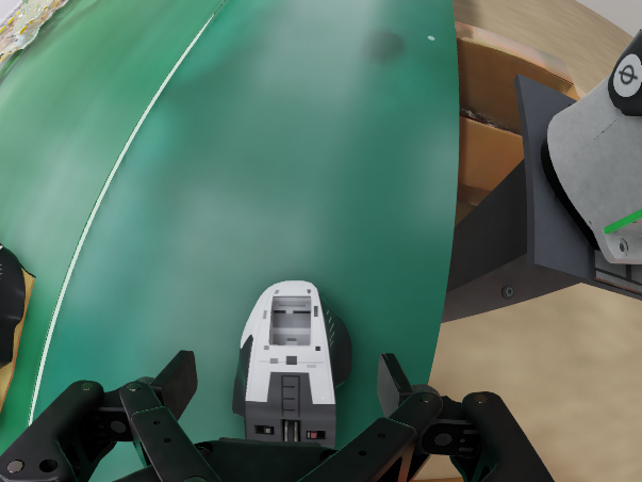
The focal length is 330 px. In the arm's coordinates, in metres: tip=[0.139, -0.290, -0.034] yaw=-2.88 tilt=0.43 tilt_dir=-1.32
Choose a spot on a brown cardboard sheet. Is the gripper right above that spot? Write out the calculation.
Brown cardboard sheet: at (5, 376)
Going straight down, the gripper lands at: (288, 360)
Gap right in the picture: about -0.260 m
Gap up in the picture: about -0.052 m
Picture right, in the arm's axes = (cos(yaw), sin(yaw)) = (cos(-2.88), sin(-2.88)) = (-0.966, -0.259)
Picture up, in the arm's axes = (-sin(yaw), cos(yaw)) = (0.259, -0.966)
Move = gap right * picture right + gap up * picture up = -0.260 * (-0.966, -0.259) + (-0.052) * (0.259, -0.966) = (0.238, 0.118) m
Target = tip + move = (0.139, -0.290) + (0.238, 0.118) = (0.377, -0.172) m
Length of the move = sqrt(0.238^2 + 0.118^2) = 0.266 m
Lined up (within 0.02 m)? 0.266 >= 0.02, so no
